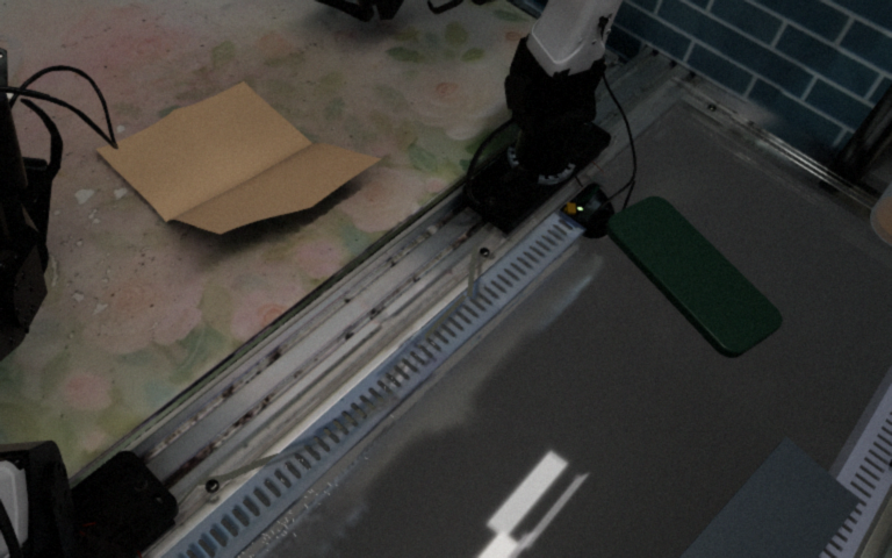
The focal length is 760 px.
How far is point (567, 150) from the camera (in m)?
0.807
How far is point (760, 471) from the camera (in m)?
0.688
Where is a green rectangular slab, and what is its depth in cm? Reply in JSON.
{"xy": [649, 223], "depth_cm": 83.9}
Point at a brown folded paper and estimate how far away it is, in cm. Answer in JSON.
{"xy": [207, 186], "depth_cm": 80.2}
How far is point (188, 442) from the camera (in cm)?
64.7
